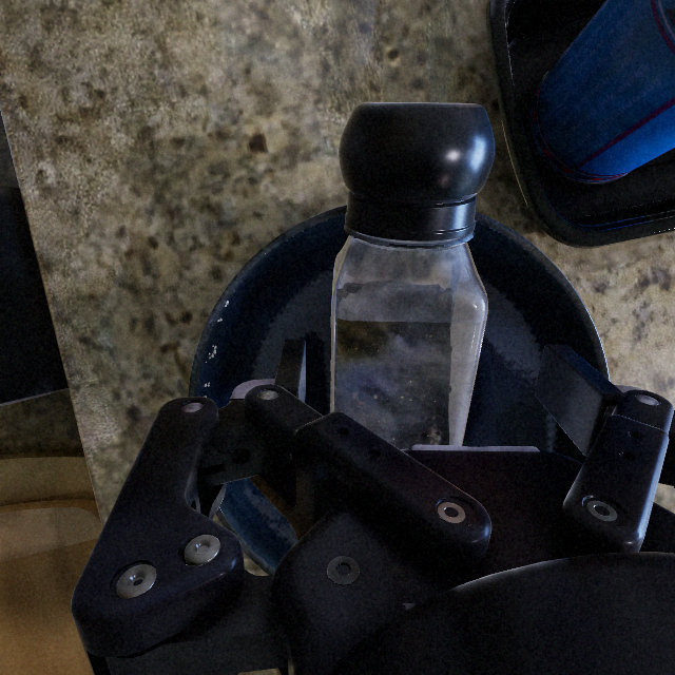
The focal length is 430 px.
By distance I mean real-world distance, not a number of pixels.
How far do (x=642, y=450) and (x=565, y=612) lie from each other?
62 mm

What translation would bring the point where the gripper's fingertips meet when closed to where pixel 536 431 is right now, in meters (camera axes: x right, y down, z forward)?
(0.070, 0.043, 0.049)

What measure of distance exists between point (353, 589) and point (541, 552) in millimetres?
32

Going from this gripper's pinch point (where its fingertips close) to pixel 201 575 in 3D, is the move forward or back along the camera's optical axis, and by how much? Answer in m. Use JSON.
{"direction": "back", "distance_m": 0.107}

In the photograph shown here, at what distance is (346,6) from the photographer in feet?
0.812

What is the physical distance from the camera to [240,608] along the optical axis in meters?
0.069

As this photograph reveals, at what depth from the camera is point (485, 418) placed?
241mm

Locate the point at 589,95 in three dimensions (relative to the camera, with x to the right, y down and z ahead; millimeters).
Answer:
(110, -106, 190)

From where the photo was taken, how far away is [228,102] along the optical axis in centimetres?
24.9

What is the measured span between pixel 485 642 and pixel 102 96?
307 millimetres

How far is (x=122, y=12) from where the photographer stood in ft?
0.816

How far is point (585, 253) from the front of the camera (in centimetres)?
25.0

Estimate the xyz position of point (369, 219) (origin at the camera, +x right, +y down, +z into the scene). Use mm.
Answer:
(11, -39, 142)

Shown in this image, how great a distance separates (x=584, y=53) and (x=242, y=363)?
8.23 inches

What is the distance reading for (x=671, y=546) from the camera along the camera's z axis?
0.243 ft

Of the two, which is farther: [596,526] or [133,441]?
[133,441]

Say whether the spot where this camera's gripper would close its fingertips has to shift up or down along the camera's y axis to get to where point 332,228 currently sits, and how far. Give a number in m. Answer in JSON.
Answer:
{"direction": "up", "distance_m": 0.054}

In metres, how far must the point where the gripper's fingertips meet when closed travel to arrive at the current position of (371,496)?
0.099

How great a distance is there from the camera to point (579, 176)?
0.237m

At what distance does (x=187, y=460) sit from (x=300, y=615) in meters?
0.040

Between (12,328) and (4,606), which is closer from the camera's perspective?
(12,328)

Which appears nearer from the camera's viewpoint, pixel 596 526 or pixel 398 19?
pixel 596 526

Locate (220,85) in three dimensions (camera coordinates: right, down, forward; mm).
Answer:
(-67, -144, 249)

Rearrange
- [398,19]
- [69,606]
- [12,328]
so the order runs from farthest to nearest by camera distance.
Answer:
[69,606], [12,328], [398,19]

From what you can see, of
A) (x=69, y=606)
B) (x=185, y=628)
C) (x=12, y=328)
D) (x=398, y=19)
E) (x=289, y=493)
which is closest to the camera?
(x=185, y=628)

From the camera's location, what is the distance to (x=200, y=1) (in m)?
0.248

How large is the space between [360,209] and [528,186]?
0.108 meters
